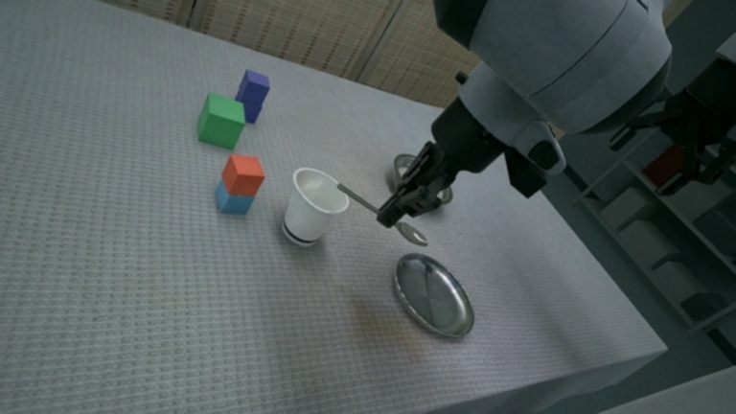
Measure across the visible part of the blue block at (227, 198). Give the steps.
True size ≈ 4.8 cm
Endpoints: (215, 191), (248, 210)
Size in pixels = sqrt((248 - 215)^2 + (210 - 191)^2) = 38 px
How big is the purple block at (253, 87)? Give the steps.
True size ≈ 4.7 cm
Endpoints: (249, 101), (259, 73)
Size in pixels = sqrt((259 - 249)^2 + (101 - 73)^2) = 30 px
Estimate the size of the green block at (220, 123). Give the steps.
True size ≈ 7.3 cm
Endpoints: (213, 145), (229, 98)
Size in pixels = sqrt((229 - 213)^2 + (145 - 98)^2) = 50 px
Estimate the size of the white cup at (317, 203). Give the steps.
True size ≈ 9.8 cm
Endpoints: (308, 245), (324, 173)
Size in pixels = sqrt((324 - 308)^2 + (245 - 173)^2) = 74 px
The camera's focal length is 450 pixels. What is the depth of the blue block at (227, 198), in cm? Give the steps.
Depth = focal length * true size / size in pixels = 450 * 4.8 / 38 = 56.8 cm
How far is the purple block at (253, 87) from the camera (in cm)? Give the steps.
Depth = focal length * true size / size in pixels = 450 * 4.7 / 30 = 70.5 cm
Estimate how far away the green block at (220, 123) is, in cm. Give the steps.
Depth = focal length * true size / size in pixels = 450 * 7.3 / 50 = 65.7 cm
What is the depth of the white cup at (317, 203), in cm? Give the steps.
Depth = focal length * true size / size in pixels = 450 * 9.8 / 74 = 59.6 cm
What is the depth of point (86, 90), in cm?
59.2
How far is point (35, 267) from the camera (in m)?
0.403
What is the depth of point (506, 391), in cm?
62.2
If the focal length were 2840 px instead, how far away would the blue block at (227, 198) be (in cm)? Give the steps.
Depth = focal length * true size / size in pixels = 2840 * 4.8 / 38 = 358.7 cm
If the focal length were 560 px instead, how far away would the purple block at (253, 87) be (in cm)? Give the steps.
Depth = focal length * true size / size in pixels = 560 * 4.7 / 30 = 87.7 cm
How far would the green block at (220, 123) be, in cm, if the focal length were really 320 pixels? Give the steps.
Depth = focal length * true size / size in pixels = 320 * 7.3 / 50 = 46.7 cm
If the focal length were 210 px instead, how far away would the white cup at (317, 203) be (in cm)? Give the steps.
Depth = focal length * true size / size in pixels = 210 * 9.8 / 74 = 27.8 cm
